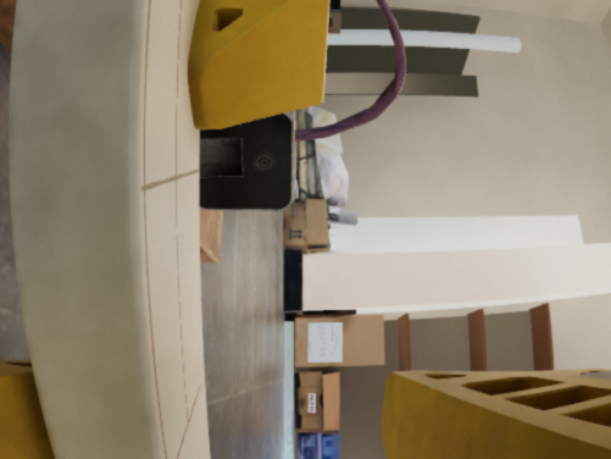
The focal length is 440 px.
Input: How far is pixel (75, 34) from where the picture was taken in inches? Leave out the unit.
Output: 1.7
Input: Does pixel (261, 71) lie beyond 4 inches of the camera? (Y/N)
Output: N
Input: Straight-line distance, pixel (75, 34) to pixel (457, 385) in inches? Leave out the unit.
Output: 2.6
Input: Pick the farther one: pixel (253, 156) or pixel (457, 385).
Output: pixel (253, 156)
